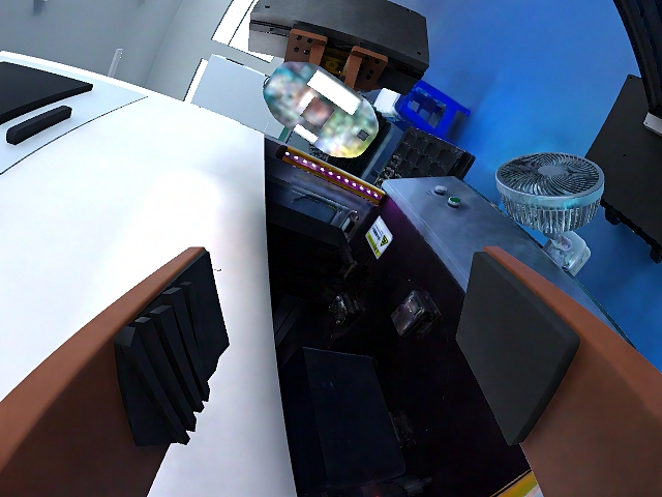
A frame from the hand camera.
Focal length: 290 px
Input: Along the viewing direction, how far away is the round fan at (570,201)? I need it in centimeters. Round it.
Output: 30
Input: Nearer to camera: the yellow light curtain post at (316,172), or the point at (587,94)?
Output: yellow light curtain post at (316,172)
Input: Depth to the point at (238,272), please. I need it in centimeters. Round it.
Output: 20
Input: distance camera the point at (504,421)
I need it in centimeters. Round it.
Output: 4
Input: Is the point at (98,185) at a shallower depth than the point at (96,231)? (yes/no)
Output: No.
Input: Check whether the point at (410,75) lies at a greater depth than the point at (284,110). (yes/no)
Output: Yes.
